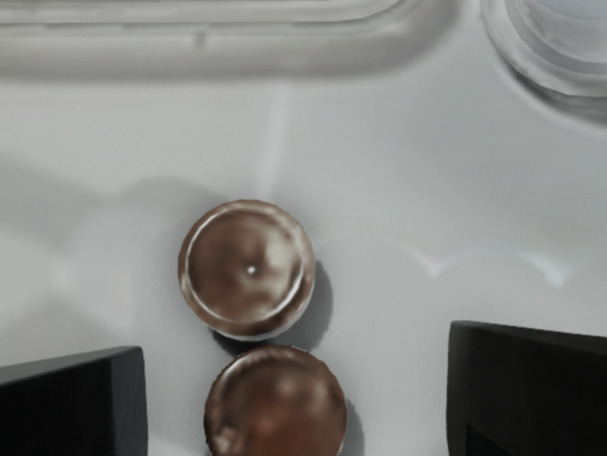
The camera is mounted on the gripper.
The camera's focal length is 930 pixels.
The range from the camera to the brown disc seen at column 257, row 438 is 0.128 m.
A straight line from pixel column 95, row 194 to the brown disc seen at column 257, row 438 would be 0.047 m long.
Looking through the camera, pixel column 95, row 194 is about 0.148 m away.
